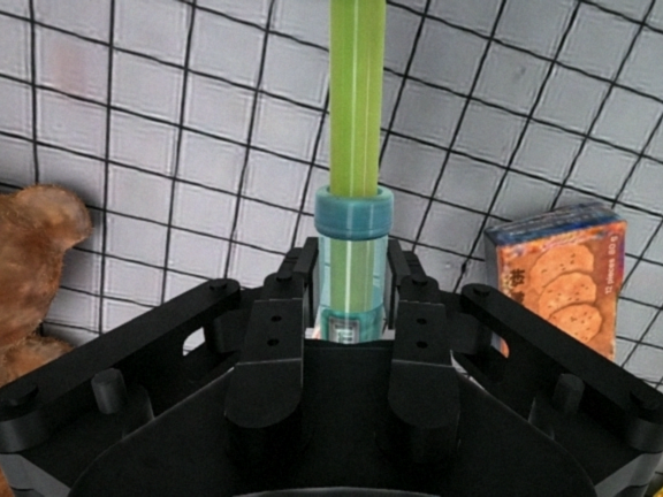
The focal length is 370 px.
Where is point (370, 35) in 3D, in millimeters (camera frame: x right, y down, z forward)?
(12, -63, 109)

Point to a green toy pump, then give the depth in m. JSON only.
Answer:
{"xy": [356, 229], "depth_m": 0.125}

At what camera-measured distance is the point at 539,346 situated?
83mm

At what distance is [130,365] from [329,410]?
0.152 ft

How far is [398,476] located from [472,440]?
0.050ft

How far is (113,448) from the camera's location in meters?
0.065

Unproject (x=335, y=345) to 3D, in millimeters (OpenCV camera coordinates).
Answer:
(2, 23, 89)

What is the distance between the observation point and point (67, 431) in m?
0.077

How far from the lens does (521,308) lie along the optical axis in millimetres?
99

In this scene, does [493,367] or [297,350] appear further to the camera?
[493,367]

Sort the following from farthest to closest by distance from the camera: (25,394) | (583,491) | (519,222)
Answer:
(519,222)
(25,394)
(583,491)

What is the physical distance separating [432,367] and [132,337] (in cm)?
6.8

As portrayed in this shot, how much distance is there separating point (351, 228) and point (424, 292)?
33 millimetres

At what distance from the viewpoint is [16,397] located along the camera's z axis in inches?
2.87

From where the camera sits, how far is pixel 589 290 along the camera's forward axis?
255 mm

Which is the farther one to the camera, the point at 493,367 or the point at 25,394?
the point at 493,367

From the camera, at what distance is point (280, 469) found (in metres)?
0.059

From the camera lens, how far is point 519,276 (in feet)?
0.838
